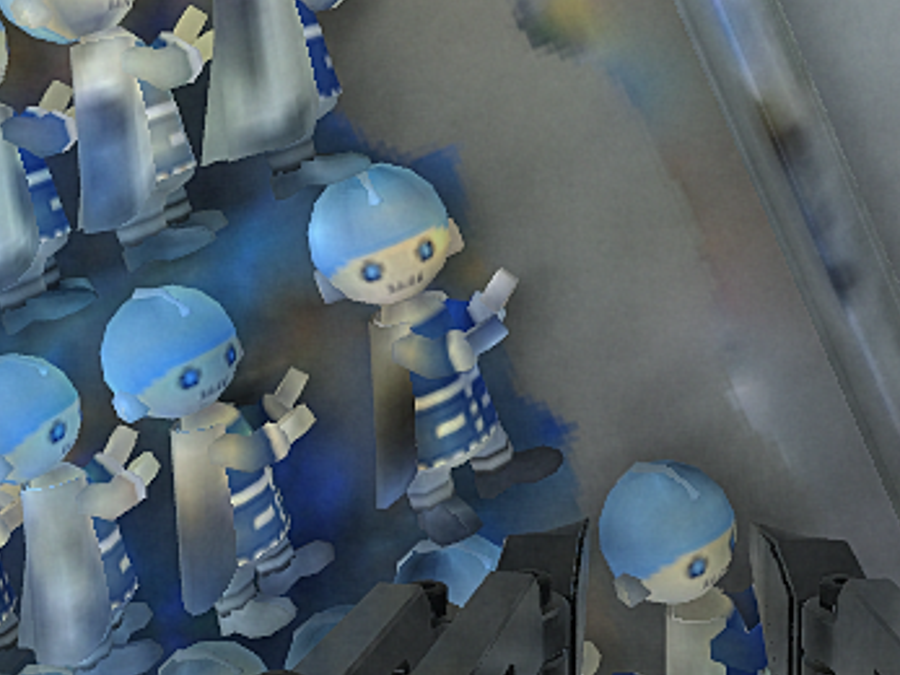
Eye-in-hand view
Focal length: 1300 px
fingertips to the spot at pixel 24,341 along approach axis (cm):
3
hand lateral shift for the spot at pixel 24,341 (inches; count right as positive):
-5
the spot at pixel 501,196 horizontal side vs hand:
left
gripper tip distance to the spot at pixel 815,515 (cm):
3
